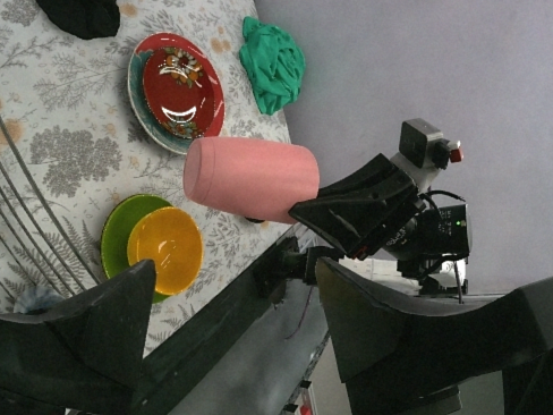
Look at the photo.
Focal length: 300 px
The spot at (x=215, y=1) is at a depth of fifty-six centimetres.
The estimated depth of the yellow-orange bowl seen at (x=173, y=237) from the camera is forty centimetres.
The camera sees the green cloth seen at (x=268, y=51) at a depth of sixty-three centimetres.
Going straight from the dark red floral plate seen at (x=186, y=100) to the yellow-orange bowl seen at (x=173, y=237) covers twenty-three centimetres.
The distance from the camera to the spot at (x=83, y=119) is thirty-one centimetres.
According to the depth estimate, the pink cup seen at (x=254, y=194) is twenty-four centimetres from the camera.
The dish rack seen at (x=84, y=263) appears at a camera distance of twenty centimetres.
